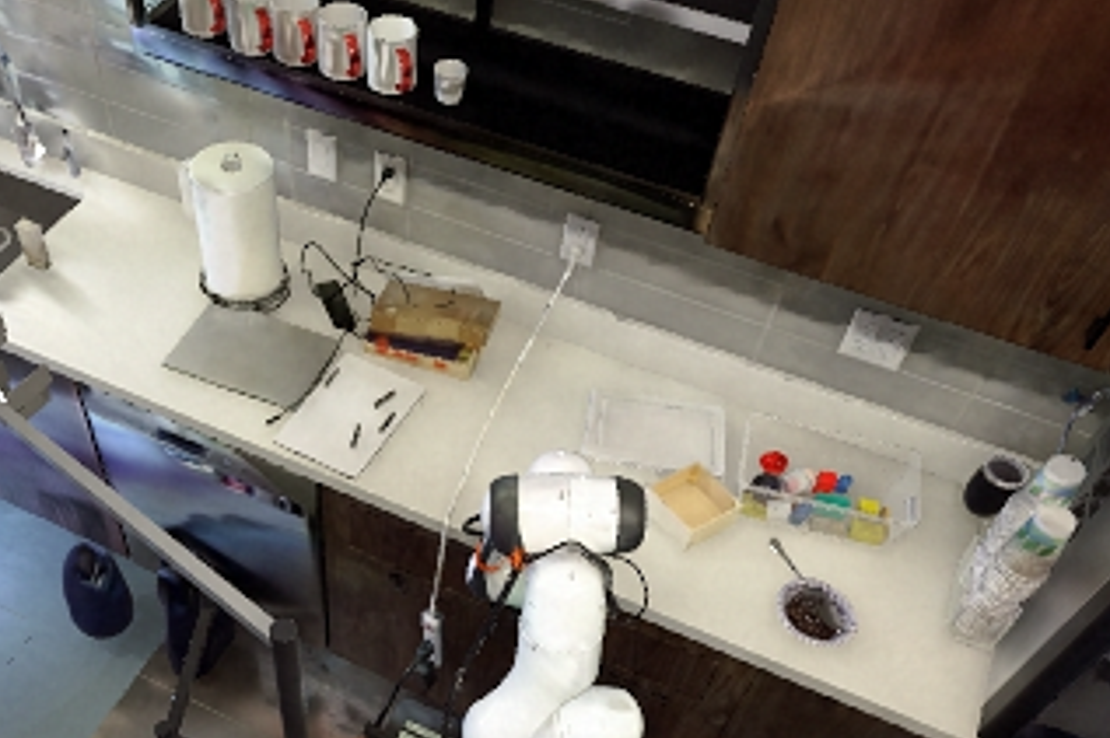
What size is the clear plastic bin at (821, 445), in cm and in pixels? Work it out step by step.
Physical size ≈ 34.7 cm
Edges: (738, 462), (920, 504)
Apparent size = √((920 - 738)² + (504 - 462)²) = 187 px
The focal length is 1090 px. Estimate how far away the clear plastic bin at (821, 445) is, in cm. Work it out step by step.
Distance = focal length × physical size / apparent size = 1090 × 34.7 / 187 = 202.3 cm
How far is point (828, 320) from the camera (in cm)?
210.0
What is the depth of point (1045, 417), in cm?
203.9
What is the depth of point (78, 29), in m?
2.445
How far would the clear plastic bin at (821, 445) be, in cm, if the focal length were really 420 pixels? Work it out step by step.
Distance = focal length × physical size / apparent size = 420 × 34.7 / 187 = 77.9 cm
